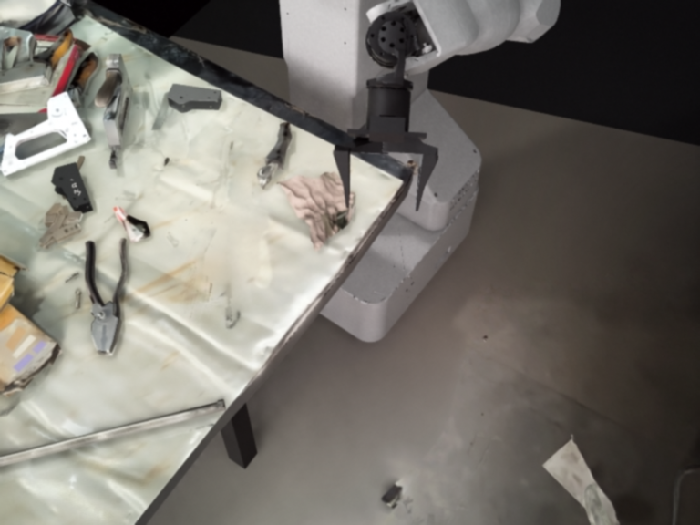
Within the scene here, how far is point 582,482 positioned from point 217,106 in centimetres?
123.2

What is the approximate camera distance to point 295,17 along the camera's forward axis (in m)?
1.507

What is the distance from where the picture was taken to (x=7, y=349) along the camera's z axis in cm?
116.1

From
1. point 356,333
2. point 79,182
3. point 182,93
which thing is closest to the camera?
point 79,182

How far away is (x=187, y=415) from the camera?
3.674ft

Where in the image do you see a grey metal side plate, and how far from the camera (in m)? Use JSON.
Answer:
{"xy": [191, 101], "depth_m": 1.482}

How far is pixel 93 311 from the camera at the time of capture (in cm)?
121.3

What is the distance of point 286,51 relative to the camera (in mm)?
1597

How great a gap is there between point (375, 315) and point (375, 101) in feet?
3.235

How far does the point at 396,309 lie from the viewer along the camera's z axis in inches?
80.09

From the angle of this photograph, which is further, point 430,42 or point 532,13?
point 532,13

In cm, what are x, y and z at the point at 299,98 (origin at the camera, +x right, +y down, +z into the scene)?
(-10.7, -34.6, 168.3)

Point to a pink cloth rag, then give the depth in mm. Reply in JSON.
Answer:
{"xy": [329, 190], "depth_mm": 1364}

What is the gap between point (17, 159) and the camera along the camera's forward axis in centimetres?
136.8

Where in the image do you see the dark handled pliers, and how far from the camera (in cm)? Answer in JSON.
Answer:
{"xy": [102, 324], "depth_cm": 120.0}

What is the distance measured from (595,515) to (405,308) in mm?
1134

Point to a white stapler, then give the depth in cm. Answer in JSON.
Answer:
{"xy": [66, 127], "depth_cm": 139.5}

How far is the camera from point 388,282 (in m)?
1.941

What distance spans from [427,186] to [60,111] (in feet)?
2.905

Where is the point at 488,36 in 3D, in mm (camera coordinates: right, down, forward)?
(204, -334, 1175)
